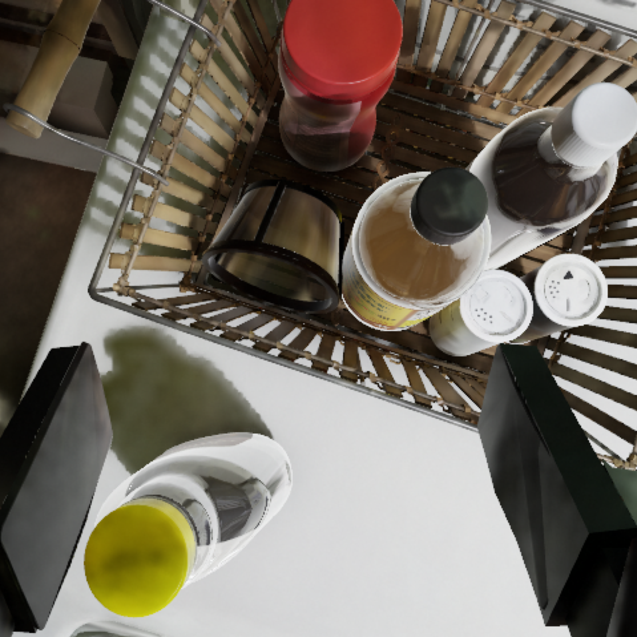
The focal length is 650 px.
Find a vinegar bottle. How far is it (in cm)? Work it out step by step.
Pixel: (386, 261)
Edges: (356, 219), (462, 296)
Size in the image = sqrt((462 - 356)^2 + (296 - 219)^2) = 131 px
True size ≈ 6.5 cm
Depth = focal length * true size / size in the image = 650 * 6.5 / 131 = 32.3 cm
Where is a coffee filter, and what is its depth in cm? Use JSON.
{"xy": [258, 259], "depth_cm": 44.7}
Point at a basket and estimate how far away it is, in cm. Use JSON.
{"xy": [49, 77], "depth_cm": 34.6}
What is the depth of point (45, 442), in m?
0.086
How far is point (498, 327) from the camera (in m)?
0.358
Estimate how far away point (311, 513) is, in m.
0.442
